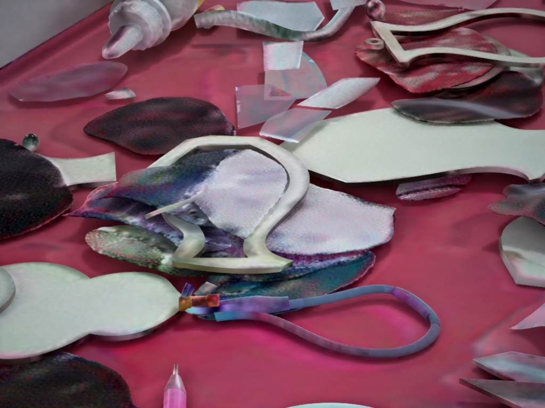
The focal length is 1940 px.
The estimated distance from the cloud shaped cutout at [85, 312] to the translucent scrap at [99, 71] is 24 cm.
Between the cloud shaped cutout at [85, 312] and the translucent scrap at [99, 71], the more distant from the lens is the translucent scrap.
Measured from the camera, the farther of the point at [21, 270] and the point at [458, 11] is the point at [458, 11].
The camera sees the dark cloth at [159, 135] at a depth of 93 cm.
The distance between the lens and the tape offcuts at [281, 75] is 98 cm.
